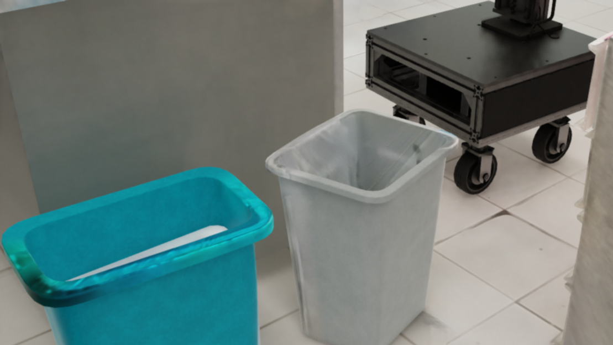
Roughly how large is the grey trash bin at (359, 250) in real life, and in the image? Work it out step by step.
Physical size ≈ 53.1 cm
Edges: (323, 341), (370, 109)
Apparent size = sqrt((370 - 323)^2 + (341 - 109)^2) = 237 px
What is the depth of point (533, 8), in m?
2.319
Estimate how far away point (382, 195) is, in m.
1.505
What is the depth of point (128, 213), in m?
1.550
